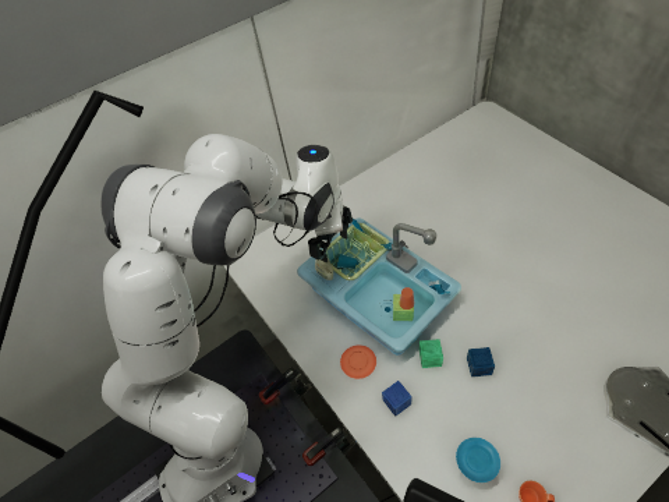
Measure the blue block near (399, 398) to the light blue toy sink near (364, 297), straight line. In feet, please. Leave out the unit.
1.0

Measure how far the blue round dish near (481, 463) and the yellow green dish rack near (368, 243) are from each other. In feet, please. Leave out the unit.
2.2

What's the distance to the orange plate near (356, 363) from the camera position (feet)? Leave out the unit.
4.3

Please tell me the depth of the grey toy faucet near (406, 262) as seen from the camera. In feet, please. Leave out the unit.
4.5

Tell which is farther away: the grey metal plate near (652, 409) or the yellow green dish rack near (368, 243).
yellow green dish rack

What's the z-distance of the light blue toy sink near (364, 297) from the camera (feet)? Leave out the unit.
4.6

